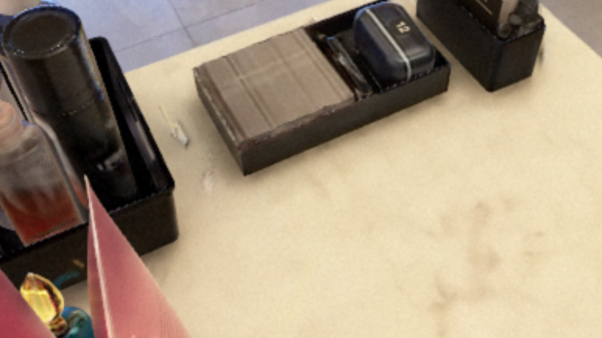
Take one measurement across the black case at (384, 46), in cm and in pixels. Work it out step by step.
Actual span ~ 5.1 cm
Edges: (363, 62), (417, 25)
Apparent span = sqrt((417 - 363)**2 + (62 - 25)**2) = 65 px
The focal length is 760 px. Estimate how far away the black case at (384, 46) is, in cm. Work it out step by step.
Distance from the camera = focal length * actual span / apparent span = 760 * 5.1 / 65 = 59.6 cm
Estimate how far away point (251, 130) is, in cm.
52.8
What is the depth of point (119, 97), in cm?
57.2
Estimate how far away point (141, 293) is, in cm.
29.6
